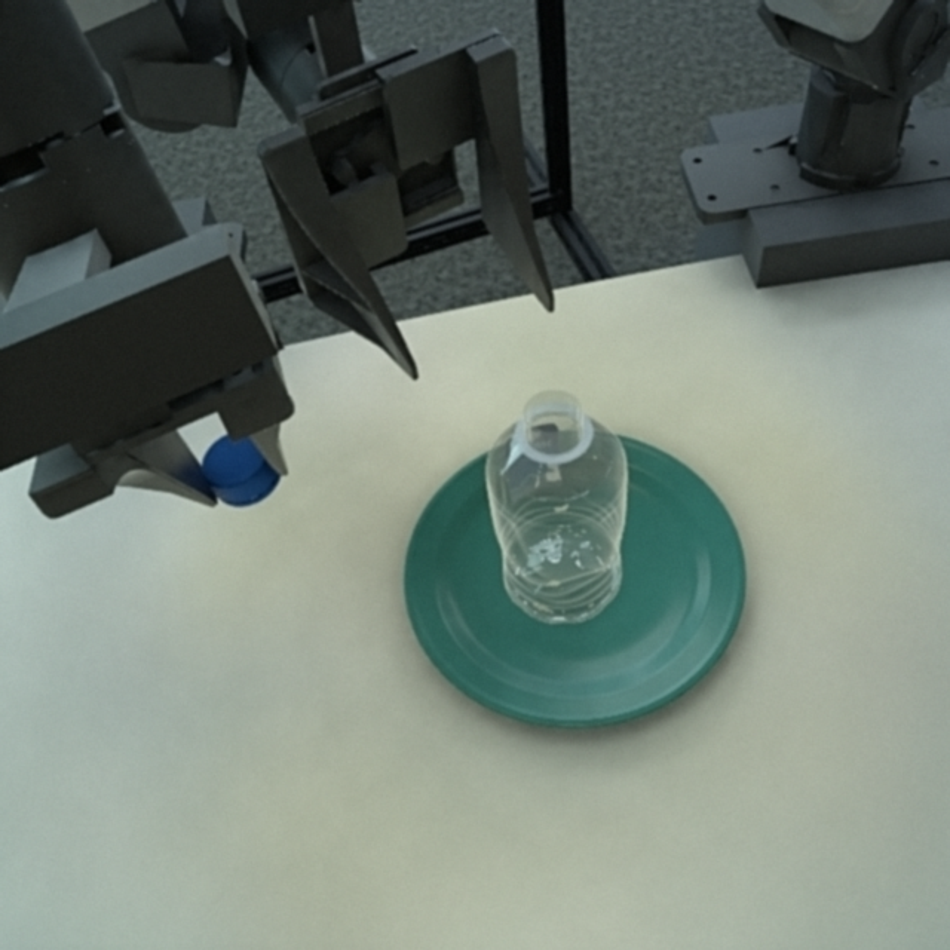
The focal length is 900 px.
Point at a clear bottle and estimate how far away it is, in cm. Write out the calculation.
Position in the image: (573, 549)
Endpoints: (489, 506), (626, 506)
Apparent span = 626 - 489 = 137 px
Actual span ≈ 5.9 cm
Distance = focal length * actual span / apparent span = 900 * 5.9 / 137 = 38.8 cm
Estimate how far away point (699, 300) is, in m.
0.57
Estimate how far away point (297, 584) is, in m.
0.49
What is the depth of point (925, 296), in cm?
55.3
